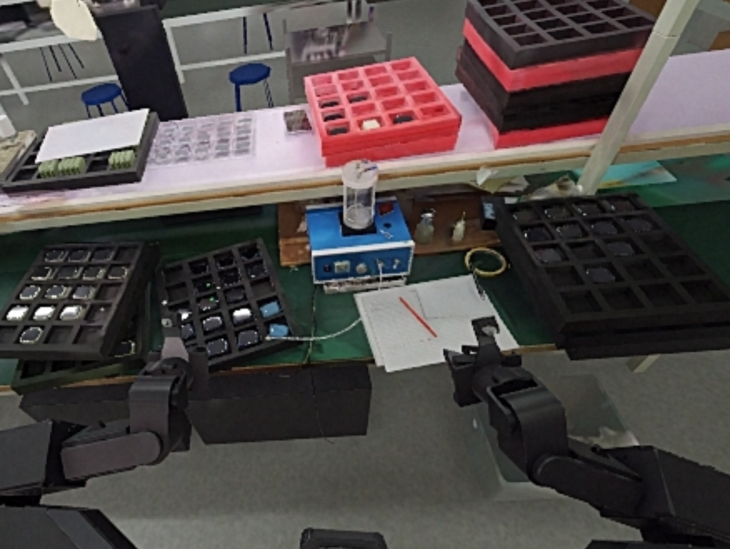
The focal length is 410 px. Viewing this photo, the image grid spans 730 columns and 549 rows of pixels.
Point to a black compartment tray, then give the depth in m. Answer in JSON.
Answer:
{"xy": [682, 284], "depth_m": 0.962}

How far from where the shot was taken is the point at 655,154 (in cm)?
113.2

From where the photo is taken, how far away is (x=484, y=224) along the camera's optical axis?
4.001ft

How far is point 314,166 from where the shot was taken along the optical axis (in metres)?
1.027

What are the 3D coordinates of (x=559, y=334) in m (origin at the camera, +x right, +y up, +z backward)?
(0.340, -0.106, -0.909)

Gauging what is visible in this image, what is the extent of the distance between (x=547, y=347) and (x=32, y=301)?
120.7 cm

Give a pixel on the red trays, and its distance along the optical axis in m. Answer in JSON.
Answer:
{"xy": [409, 95], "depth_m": 1.107}

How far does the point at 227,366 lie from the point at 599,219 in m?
0.903

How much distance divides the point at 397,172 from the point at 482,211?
1.100 ft

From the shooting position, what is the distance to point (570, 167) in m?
1.110

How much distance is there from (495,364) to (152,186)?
86.8 cm

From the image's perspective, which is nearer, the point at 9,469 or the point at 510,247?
the point at 9,469

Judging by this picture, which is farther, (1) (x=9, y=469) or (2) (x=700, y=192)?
(2) (x=700, y=192)

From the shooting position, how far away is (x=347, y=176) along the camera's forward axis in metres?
0.913

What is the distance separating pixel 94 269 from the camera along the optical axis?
91.9 centimetres

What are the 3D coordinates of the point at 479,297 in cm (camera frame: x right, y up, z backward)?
(24.1, -4.5, -108.6)

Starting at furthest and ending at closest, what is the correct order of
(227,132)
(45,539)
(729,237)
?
(729,237), (227,132), (45,539)

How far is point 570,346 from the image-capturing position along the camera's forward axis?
3.008 ft

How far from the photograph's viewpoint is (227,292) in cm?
100.6
